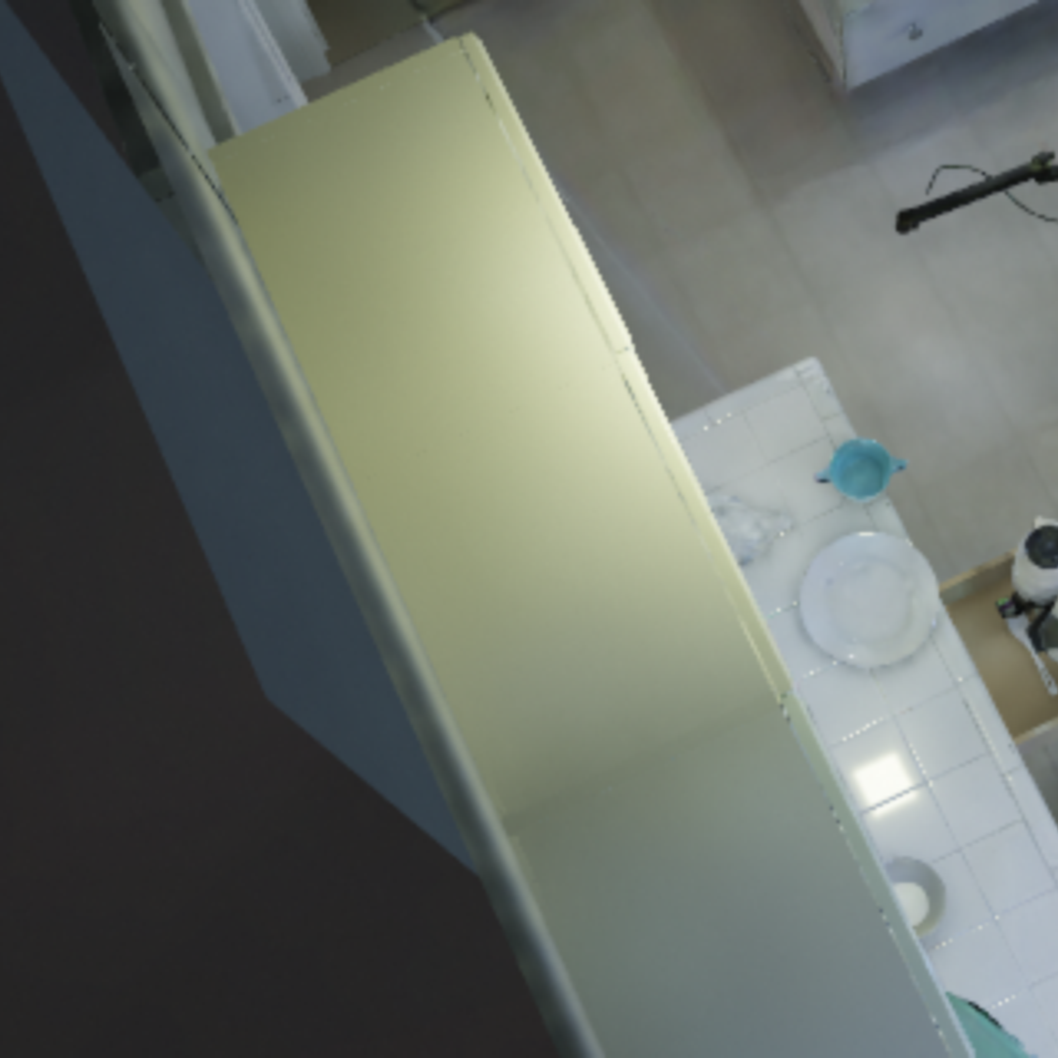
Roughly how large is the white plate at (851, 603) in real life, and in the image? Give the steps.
Actual size ≈ 20.9 cm
Edges: (800, 600), (938, 600)
Apparent size = 938 − 800 = 138 px
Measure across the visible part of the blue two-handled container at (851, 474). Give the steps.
Actual size ≈ 10.1 cm
Edges: (833, 453), (887, 485)
Apparent size = √((887 − 833)² + (485 − 453)²) = 63 px
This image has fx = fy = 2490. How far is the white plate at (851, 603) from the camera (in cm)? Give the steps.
Distance = focal length × actual size ÷ apparent size = 2490 × 20.9 ÷ 138 = 377.1 cm
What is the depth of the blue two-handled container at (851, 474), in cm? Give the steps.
Distance = focal length × actual size ÷ apparent size = 2490 × 10.1 ÷ 63 = 399.2 cm
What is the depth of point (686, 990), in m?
2.279
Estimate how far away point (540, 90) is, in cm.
512.4
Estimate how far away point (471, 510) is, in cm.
243.1
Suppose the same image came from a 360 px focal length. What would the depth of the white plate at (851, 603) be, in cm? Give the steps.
Distance = focal length × actual size ÷ apparent size = 360 × 20.9 ÷ 138 = 54.5 cm
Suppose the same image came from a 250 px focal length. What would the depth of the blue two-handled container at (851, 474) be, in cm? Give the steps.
Distance = focal length × actual size ÷ apparent size = 250 × 10.1 ÷ 63 = 40.1 cm
